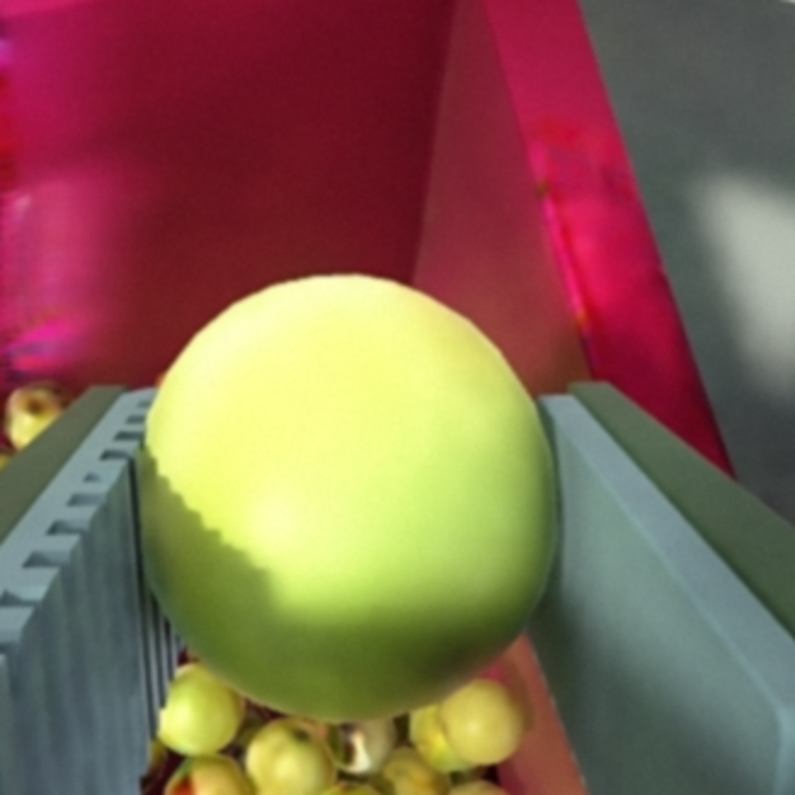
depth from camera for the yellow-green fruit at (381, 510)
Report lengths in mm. Approximately 58 millimetres
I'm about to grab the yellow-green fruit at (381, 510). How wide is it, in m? Approximately 0.030 metres
